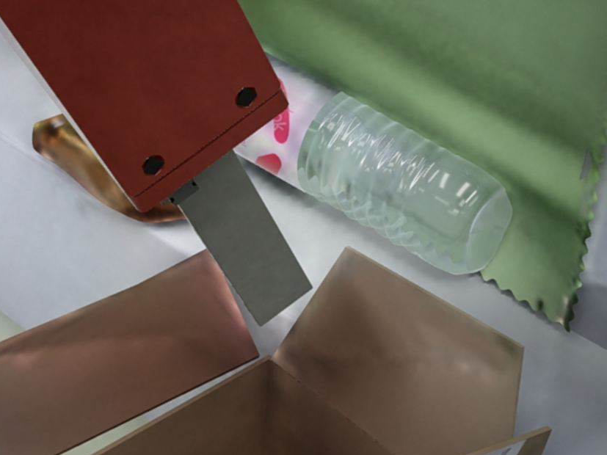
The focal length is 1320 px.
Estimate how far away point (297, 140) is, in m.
0.653
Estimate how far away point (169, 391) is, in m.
0.592
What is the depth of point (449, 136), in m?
0.605
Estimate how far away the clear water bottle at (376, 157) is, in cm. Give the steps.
True size ≈ 5.3 cm
Edges: (345, 214), (396, 121)
Size in pixels = √((396 - 345)² + (214 - 121)²) = 106 px
Distance = focal length · true size / size in pixels = 1320 · 5.3 / 106 = 66.0 cm
